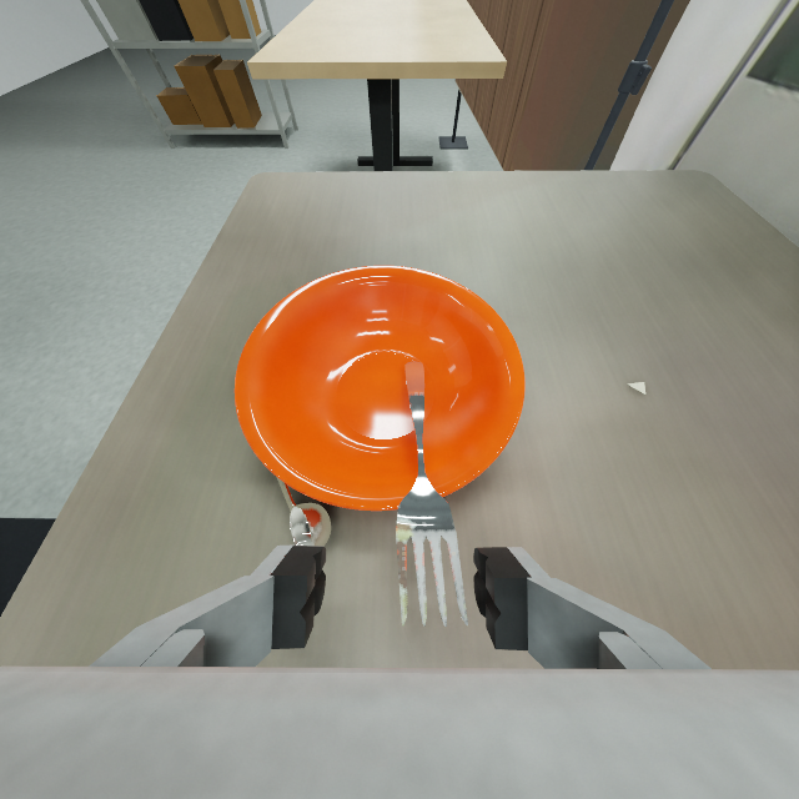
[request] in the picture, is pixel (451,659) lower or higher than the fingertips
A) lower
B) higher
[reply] A
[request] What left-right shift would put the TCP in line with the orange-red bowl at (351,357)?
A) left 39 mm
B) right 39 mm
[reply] A
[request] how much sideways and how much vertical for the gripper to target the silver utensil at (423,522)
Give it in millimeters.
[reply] Right 10 mm; up 3 mm
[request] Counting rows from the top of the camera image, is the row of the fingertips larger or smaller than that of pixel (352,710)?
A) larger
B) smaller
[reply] B
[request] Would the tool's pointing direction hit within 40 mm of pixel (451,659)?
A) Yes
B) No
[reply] B
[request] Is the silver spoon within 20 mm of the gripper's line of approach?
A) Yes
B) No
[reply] B
